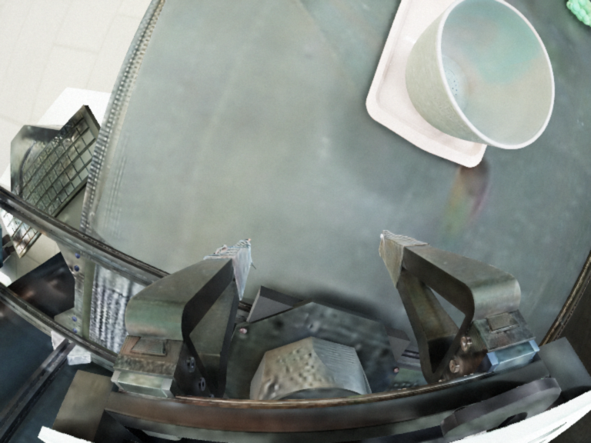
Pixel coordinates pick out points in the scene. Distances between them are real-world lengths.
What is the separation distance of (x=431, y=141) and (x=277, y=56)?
0.176 m

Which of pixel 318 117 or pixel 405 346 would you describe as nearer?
pixel 318 117

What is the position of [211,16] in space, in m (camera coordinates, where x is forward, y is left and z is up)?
(0.243, 0.086, 0.208)

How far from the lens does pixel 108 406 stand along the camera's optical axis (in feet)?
0.179

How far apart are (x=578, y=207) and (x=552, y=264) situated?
0.332ft

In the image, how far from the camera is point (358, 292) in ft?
1.068

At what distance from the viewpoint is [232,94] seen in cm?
26.6

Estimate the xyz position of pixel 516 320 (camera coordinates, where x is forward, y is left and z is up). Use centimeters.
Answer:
(6.9, -6.7, -3.0)

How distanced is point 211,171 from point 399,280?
219mm

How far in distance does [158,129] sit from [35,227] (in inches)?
8.41

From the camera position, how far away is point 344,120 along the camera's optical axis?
27.7 cm

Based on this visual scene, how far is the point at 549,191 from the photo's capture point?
0.304m

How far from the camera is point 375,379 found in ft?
1.038

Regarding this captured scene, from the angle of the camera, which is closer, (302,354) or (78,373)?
(78,373)

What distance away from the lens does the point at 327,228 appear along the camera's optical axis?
30.4 centimetres

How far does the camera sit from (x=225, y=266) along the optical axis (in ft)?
0.368

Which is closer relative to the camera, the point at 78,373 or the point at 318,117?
the point at 78,373
